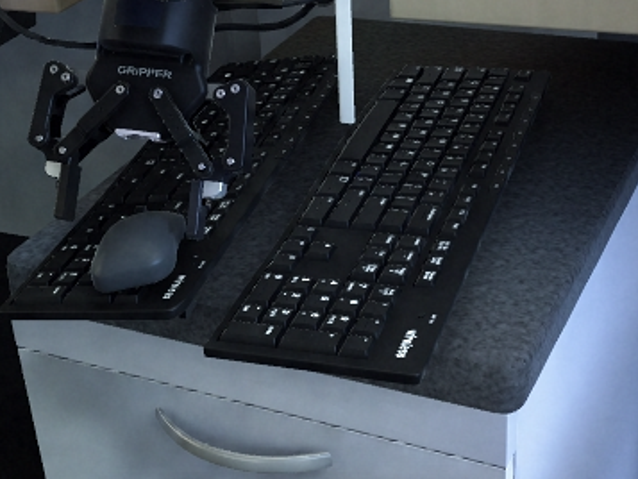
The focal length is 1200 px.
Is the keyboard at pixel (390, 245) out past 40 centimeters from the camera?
Yes
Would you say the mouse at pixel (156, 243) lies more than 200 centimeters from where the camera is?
No
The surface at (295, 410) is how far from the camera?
82 centimeters
